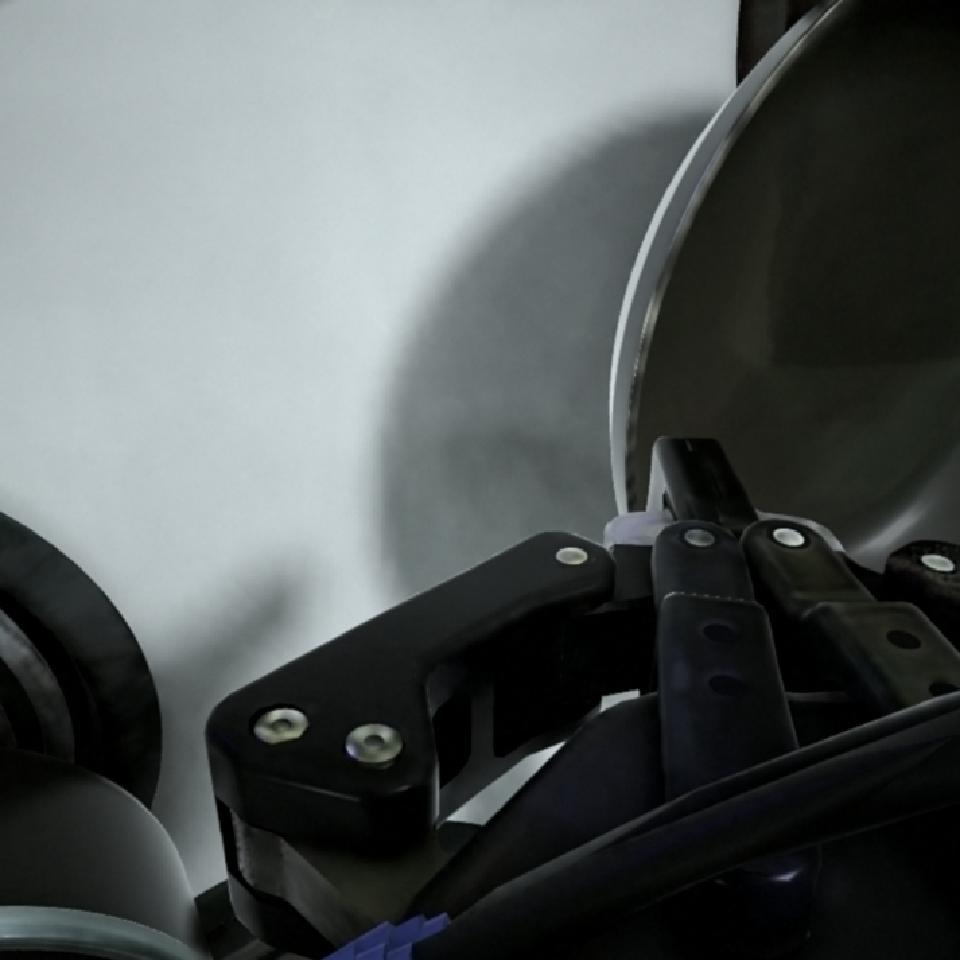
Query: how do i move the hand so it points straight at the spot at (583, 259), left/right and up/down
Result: 11 mm to the left / 18 mm up
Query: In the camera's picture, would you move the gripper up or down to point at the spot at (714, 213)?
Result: up
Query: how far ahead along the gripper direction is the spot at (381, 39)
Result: 85 mm
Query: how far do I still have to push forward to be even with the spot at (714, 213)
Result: 82 mm
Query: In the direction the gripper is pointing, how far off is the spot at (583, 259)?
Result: 115 mm
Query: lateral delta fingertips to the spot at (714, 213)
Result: 19 mm to the right
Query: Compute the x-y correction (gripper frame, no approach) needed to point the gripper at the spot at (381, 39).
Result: 63 mm to the left / 75 mm up
